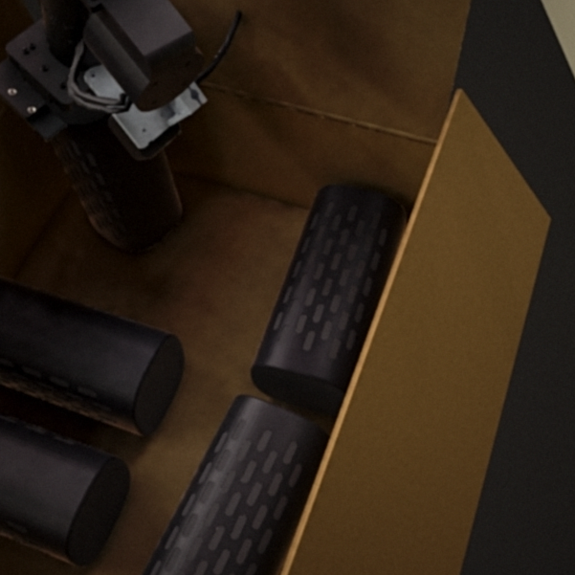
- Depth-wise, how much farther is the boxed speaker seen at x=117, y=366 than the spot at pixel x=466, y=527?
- About 84 mm further away.
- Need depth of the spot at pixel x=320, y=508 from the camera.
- Looks like 430 mm.
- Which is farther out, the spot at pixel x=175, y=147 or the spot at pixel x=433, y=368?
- The spot at pixel x=175, y=147 lies farther out.
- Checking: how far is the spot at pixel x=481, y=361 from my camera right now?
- The camera is 567 mm from the spot at pixel x=481, y=361.
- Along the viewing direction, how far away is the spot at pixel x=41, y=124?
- Somewhere near 567 mm.
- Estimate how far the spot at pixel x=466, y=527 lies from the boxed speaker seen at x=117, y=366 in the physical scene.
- That's roughly 310 mm.
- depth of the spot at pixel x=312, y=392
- Approximately 648 mm.
